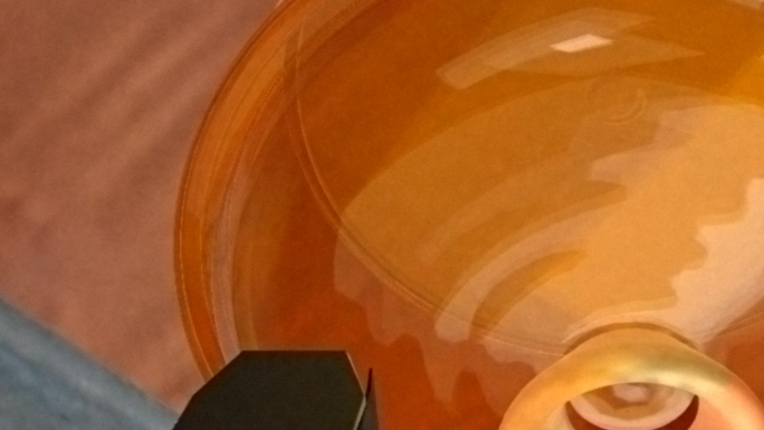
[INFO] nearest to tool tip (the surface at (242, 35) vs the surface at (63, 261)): The surface at (242, 35)
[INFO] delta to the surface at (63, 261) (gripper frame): 7.2 cm to the left, 2.5 cm down and 5.6 cm forward
